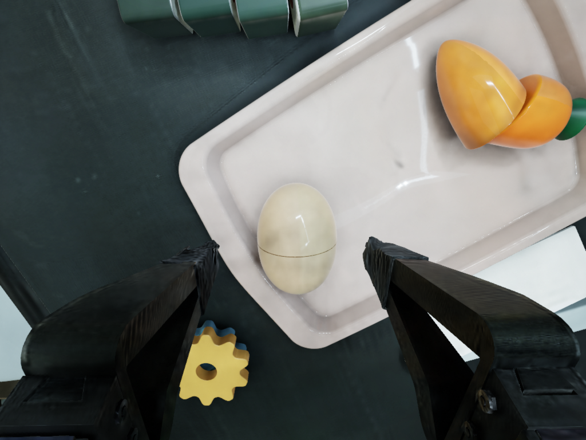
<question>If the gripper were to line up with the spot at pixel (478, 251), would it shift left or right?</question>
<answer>Right</answer>
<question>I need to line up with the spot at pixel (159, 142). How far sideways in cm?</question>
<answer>7 cm left</answer>
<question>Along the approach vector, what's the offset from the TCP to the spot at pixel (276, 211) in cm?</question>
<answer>About 2 cm</answer>
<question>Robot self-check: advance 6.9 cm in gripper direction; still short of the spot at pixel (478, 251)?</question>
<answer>No</answer>
